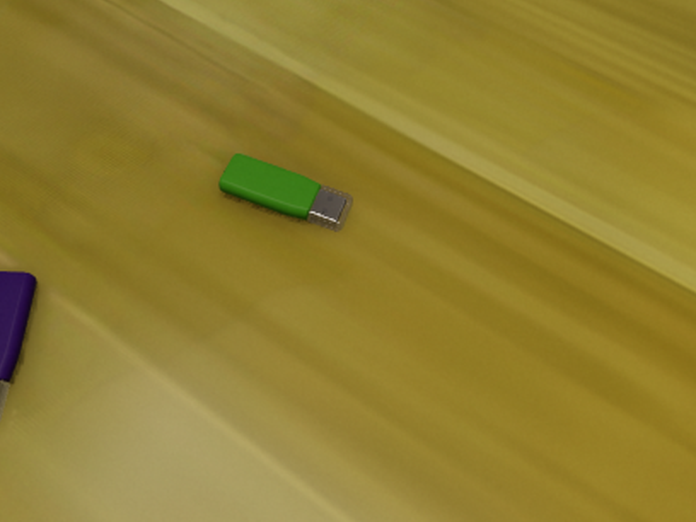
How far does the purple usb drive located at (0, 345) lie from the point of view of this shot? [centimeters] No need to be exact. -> 22
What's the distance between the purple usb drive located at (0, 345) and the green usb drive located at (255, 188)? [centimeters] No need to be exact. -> 11
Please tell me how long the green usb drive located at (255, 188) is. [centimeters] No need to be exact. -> 4
